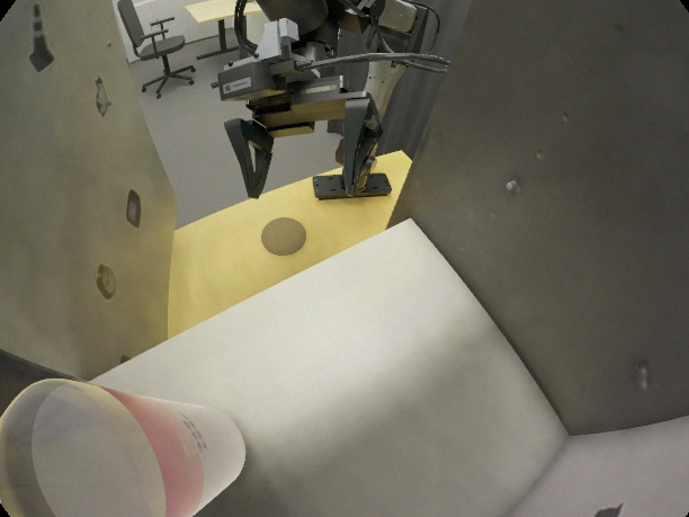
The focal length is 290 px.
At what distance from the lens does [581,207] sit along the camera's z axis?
0.424 ft

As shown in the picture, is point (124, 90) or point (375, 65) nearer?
point (124, 90)

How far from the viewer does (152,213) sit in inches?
14.53

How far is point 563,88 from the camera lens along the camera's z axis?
10.6 centimetres

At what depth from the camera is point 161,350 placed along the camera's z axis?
0.620 feet

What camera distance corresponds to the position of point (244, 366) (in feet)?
0.638

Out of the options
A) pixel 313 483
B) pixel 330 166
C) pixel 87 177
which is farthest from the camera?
pixel 330 166

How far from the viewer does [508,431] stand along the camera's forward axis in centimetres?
18.6

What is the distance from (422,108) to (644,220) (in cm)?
135.7

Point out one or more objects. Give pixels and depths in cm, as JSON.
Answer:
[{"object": "coaster", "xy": [273, 237], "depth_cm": 63.8}]

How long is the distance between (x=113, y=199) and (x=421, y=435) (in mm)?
383

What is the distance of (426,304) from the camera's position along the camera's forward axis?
23.7 centimetres

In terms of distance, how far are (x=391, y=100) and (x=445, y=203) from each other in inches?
57.97

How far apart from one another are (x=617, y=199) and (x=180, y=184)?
200.3 centimetres

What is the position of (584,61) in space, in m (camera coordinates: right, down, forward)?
(0.121, -0.101, 0.087)

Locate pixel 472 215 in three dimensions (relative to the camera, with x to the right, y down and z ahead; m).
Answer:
(0.100, -0.034, 0.212)

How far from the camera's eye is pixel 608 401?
14.0cm

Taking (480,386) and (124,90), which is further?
(124,90)
